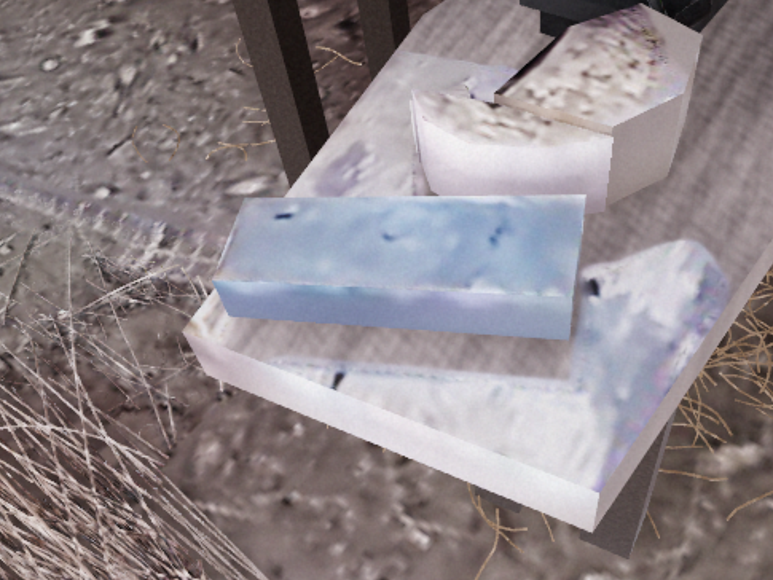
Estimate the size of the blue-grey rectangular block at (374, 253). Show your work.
Physical size ≈ 13.3 cm
Edges: (226, 243), (578, 267)
Apparent size = √((578 − 226)² + (267 − 243)²) = 353 px
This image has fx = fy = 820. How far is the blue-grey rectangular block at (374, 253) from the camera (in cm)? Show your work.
Distance from the camera = focal length × physical size / apparent size = 820 × 13.3 / 353 = 30.9 cm
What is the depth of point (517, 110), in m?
0.313
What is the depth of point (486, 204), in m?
0.301
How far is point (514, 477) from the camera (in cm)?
28.2
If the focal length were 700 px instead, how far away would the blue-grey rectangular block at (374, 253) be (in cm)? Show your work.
Distance from the camera = focal length × physical size / apparent size = 700 × 13.3 / 353 = 26.4 cm
